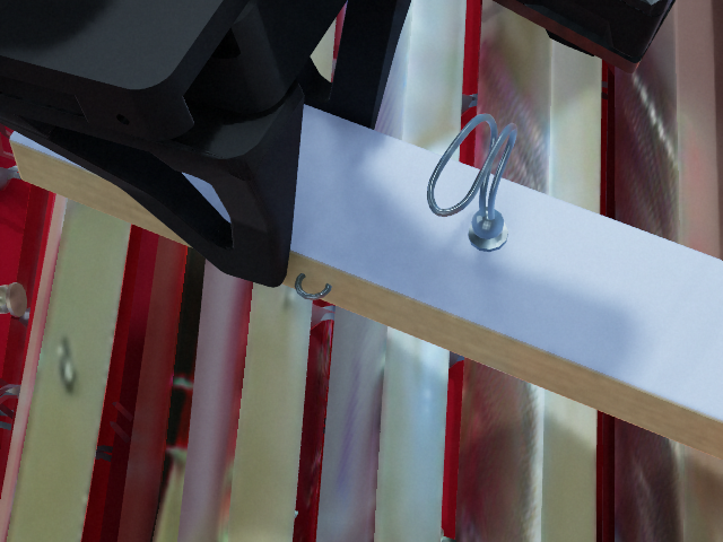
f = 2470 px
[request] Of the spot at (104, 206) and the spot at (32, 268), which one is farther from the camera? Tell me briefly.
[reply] The spot at (32, 268), I'd say.
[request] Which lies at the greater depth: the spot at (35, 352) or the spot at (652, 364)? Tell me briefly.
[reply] That's the spot at (35, 352).
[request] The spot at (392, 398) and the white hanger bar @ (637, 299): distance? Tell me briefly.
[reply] Somewhere around 3.6 inches.
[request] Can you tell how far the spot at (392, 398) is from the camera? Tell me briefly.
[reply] The depth is 21.7 inches.
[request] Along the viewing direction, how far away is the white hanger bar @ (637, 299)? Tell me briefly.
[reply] Approximately 18.8 inches.
